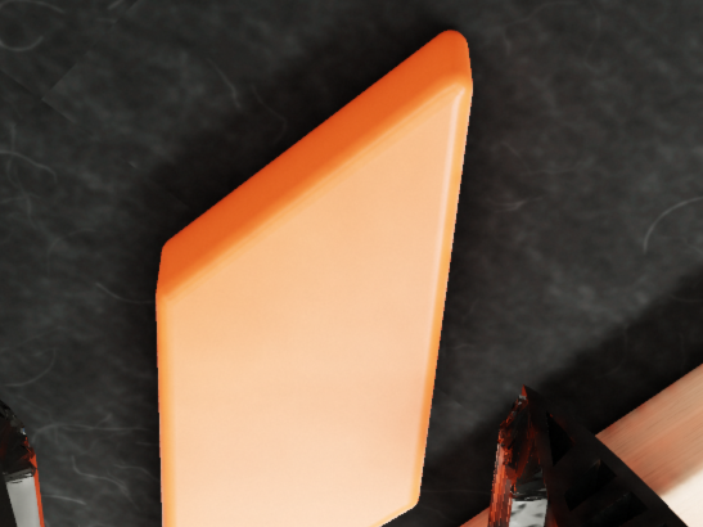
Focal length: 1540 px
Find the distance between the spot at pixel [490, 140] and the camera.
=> 132 millimeters.
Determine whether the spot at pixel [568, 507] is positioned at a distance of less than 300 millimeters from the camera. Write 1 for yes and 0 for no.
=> 1
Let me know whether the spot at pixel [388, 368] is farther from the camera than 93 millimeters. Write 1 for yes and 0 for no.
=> 1
